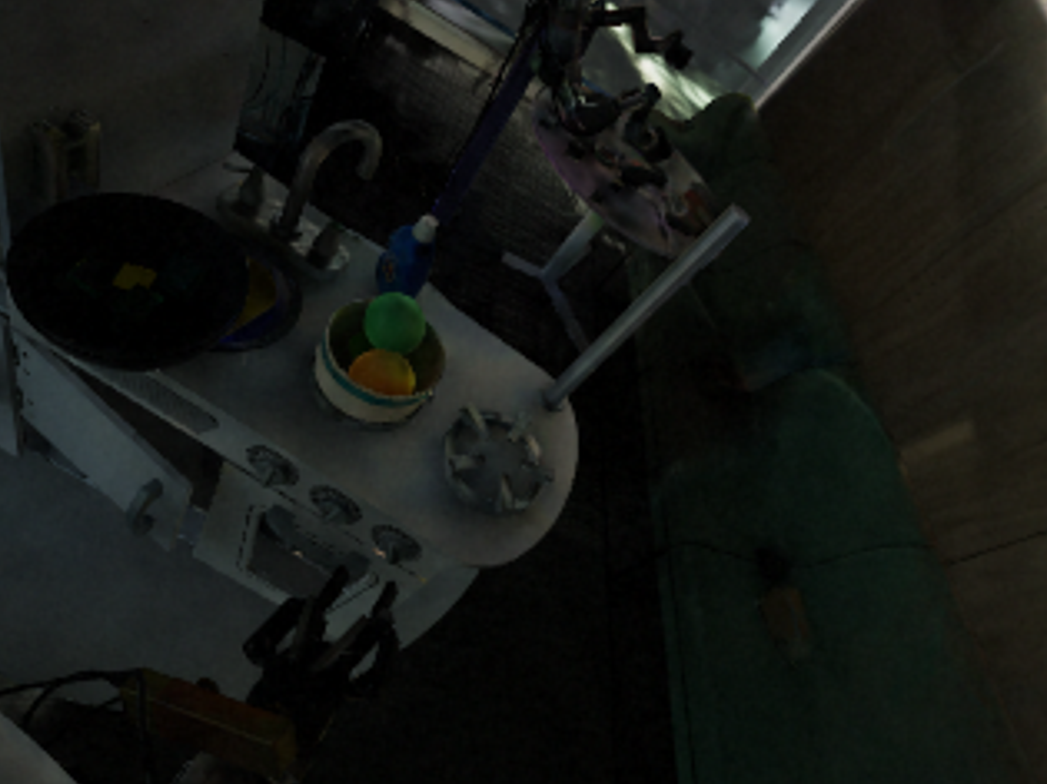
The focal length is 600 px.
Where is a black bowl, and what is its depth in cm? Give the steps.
Position in the image: (181, 227)
Edge pixels: (126, 193), (126, 358)
Size in the image = 358 - 193 = 165 px
Real size ≈ 15.3 cm
Distance = focal length · real size / size in the image = 600 · 15.3 / 165 = 55.6 cm
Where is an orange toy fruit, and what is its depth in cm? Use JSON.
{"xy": [387, 370], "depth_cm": 58.1}
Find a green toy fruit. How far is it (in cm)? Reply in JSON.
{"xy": [390, 310], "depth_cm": 58.7}
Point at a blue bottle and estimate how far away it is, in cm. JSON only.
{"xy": [400, 260], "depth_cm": 70.3}
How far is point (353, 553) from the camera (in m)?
0.671
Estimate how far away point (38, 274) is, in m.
0.508
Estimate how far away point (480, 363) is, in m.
0.780
